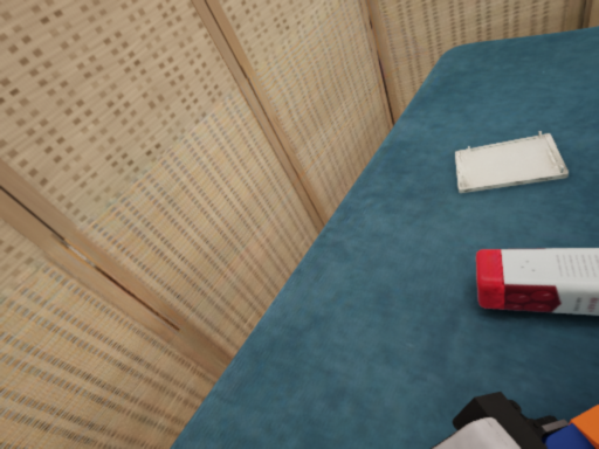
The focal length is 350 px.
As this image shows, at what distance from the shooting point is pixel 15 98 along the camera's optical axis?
49.6 centimetres

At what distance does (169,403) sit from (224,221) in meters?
0.430

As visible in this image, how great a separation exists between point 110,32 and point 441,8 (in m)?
0.805

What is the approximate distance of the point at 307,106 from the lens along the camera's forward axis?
94.2cm

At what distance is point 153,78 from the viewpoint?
63.6 centimetres

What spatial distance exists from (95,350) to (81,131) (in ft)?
1.282

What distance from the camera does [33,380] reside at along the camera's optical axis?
1.853 ft

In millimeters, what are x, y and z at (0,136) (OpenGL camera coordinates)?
(-425, 125, -491)

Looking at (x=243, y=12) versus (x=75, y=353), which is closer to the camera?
(x=75, y=353)

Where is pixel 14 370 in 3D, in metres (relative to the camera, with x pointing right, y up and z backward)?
(-0.447, -0.229, -0.543)

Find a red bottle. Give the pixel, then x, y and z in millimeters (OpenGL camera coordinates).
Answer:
[546, 284], at (260, -63, -363)

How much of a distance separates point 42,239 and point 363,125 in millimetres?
920

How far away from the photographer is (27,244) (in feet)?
1.752

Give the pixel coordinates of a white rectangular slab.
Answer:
(543, 156)

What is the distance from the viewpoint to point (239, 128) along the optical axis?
0.803 metres

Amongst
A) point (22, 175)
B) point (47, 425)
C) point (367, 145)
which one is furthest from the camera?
point (367, 145)

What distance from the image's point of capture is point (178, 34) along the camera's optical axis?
65.7 cm

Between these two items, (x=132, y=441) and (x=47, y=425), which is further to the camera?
(x=132, y=441)

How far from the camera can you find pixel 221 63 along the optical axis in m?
0.739
